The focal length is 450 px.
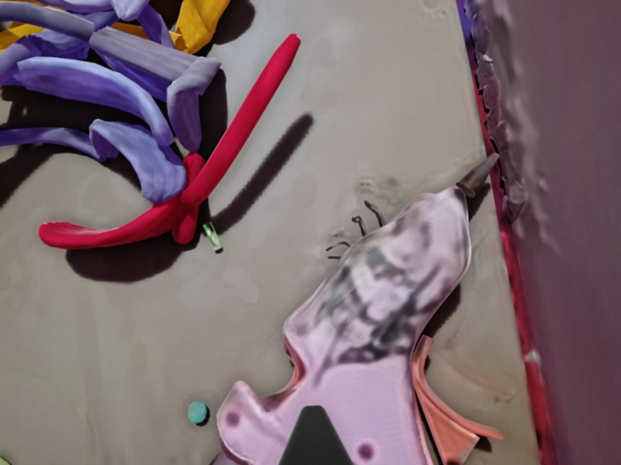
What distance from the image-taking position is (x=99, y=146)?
159 mm

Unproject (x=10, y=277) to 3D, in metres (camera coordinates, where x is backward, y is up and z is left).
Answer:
(-0.164, -0.016, 0.109)

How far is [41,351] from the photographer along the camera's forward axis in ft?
0.524

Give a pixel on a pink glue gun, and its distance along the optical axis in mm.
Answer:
[421,267], 137 mm

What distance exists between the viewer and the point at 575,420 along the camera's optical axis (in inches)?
5.68

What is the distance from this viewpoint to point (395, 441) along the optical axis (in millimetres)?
130

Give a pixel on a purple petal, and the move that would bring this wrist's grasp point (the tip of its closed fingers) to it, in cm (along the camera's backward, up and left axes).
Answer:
(181, 90), offset (-3.8, 8.9, 4.1)

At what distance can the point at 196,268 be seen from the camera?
165 mm

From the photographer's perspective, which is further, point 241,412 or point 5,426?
point 5,426

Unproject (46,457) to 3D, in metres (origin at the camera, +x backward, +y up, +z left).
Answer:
(-0.154, -0.077, 0.090)

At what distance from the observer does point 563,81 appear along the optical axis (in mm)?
132

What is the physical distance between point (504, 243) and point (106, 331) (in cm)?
15.0

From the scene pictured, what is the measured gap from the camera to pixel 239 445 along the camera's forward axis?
12.6cm

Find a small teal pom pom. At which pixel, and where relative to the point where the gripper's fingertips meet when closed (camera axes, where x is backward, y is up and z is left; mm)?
[193, 414], offset (-46, -16, 39)

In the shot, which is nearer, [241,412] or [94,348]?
[241,412]

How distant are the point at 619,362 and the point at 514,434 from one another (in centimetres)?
5.2

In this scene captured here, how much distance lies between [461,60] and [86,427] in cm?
19.4

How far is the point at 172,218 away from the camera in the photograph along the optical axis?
6.09 inches

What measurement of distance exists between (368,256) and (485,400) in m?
0.070
